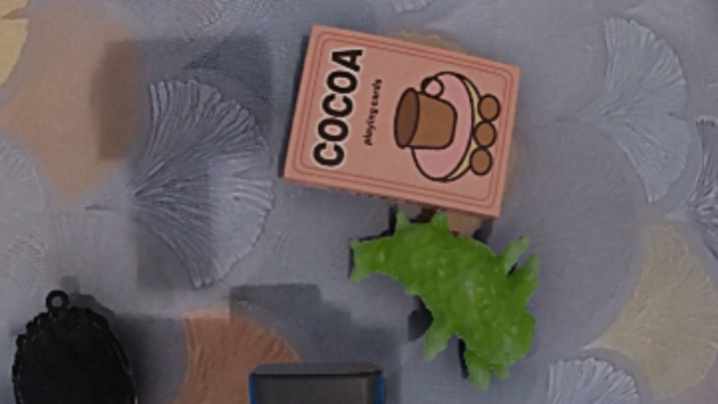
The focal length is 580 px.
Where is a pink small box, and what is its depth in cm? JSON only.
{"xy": [378, 108], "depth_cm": 13.7}
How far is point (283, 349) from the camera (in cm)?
15.4
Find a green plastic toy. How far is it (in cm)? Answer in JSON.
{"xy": [464, 305], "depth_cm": 13.6}
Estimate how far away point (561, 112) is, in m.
0.153
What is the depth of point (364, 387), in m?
0.096
